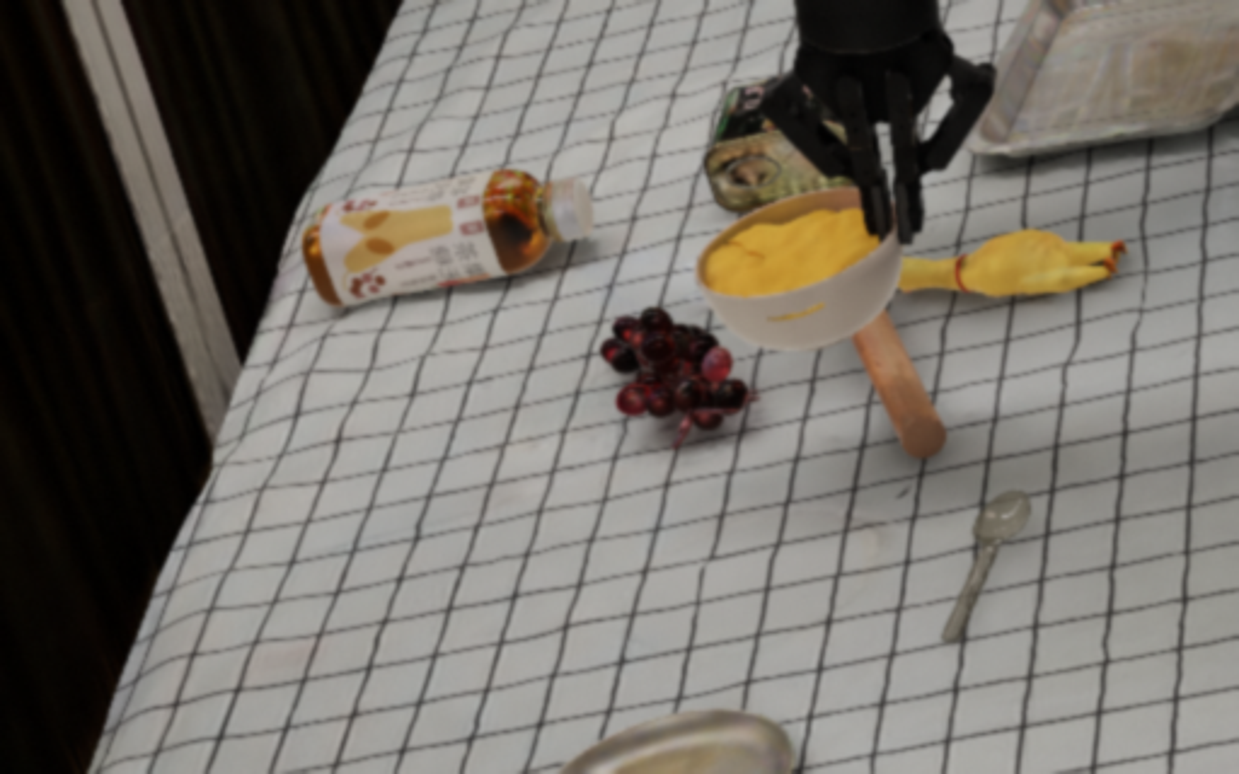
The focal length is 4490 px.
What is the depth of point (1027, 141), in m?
2.738
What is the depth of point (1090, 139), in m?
2.714
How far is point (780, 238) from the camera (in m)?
2.467
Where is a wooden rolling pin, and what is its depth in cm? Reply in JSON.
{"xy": [915, 439], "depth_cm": 244.3}
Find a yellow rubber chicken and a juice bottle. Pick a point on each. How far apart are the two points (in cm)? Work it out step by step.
Yellow rubber chicken: at (1039, 252), depth ≈ 257.5 cm
Juice bottle: at (434, 243), depth ≈ 282.8 cm
Gap across the image ≈ 35.7 cm
Depth gap = 282.8 − 257.5 = 25.3 cm
Distance = √(gap across the image² + depth gap²) = √(35.7² + 25.3²) = 43.8 cm
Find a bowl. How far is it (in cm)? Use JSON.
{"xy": [862, 284], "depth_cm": 239.0}
